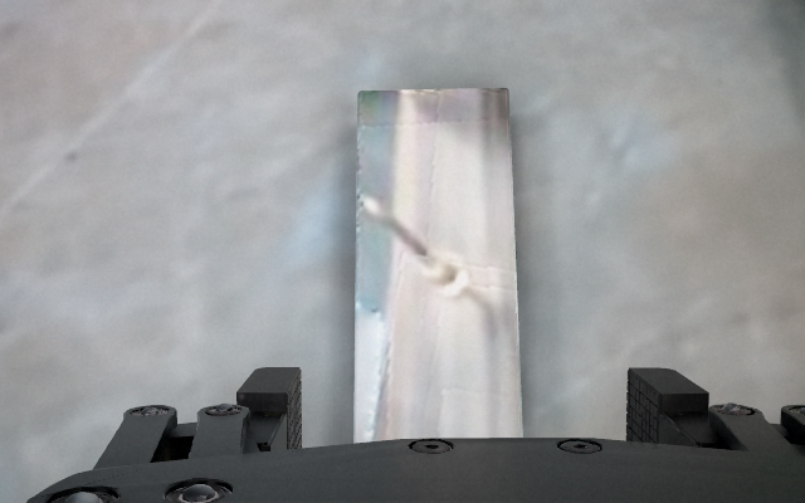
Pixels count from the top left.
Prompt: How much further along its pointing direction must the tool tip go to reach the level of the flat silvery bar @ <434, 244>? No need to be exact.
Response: The flat silvery bar @ <434, 244> is 4 centimeters ahead.

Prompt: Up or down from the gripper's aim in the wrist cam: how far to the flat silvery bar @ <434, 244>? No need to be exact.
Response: Looks like 3 centimeters up.

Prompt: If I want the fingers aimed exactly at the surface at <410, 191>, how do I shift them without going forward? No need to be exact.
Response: Move the gripper 1 centimeter to the left and 4 centimeters up.

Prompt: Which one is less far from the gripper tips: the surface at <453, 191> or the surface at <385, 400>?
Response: It's the surface at <385, 400>.

